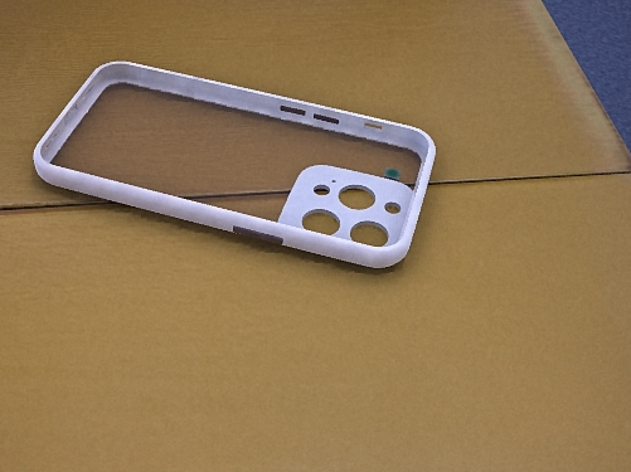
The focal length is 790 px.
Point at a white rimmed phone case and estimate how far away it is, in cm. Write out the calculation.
Pixel: (113, 145)
Edge pixels: (60, 114), (421, 204)
Size in pixels = √((421 − 60)² + (204 − 114)²) = 372 px
Actual size ≈ 15.4 cm
Distance = focal length × actual size ÷ size in pixels = 790 × 15.4 ÷ 372 = 32.7 cm
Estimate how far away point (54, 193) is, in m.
0.31
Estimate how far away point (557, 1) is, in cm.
181.5
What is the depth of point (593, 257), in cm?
29.9
